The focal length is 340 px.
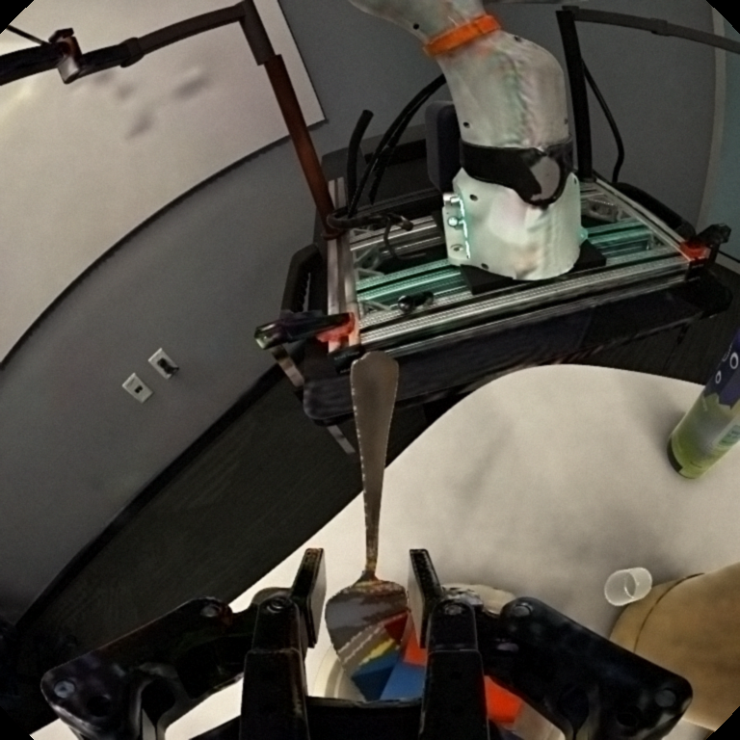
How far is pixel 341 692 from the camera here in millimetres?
146

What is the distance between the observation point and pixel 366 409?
0.453 feet

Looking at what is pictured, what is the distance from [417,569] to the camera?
0.340ft

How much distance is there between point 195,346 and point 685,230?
1438mm

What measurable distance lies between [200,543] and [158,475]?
39.9cm

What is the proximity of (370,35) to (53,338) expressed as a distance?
1.705 meters

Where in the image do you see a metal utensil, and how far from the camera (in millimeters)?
(368, 613), 157 millimeters

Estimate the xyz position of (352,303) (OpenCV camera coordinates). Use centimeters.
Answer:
(-2.1, -7.8, 40.0)

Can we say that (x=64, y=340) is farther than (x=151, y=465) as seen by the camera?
No

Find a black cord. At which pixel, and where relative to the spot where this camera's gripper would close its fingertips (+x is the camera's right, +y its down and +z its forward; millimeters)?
(617, 168), offset (476, -468, 340)

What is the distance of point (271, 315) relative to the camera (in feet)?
4.532

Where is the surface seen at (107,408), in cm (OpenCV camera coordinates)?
(-98.8, 14.3, 102.9)

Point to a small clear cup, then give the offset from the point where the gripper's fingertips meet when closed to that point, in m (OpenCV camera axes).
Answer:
(619,594), offset (0.167, 0.069, 0.030)

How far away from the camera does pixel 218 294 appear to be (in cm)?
117.9

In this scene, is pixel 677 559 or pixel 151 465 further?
pixel 151 465

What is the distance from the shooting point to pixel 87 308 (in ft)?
2.798

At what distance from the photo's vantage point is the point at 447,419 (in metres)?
0.309

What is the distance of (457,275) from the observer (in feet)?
1.260

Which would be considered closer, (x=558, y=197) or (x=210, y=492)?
(x=558, y=197)

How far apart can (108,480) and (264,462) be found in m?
0.726
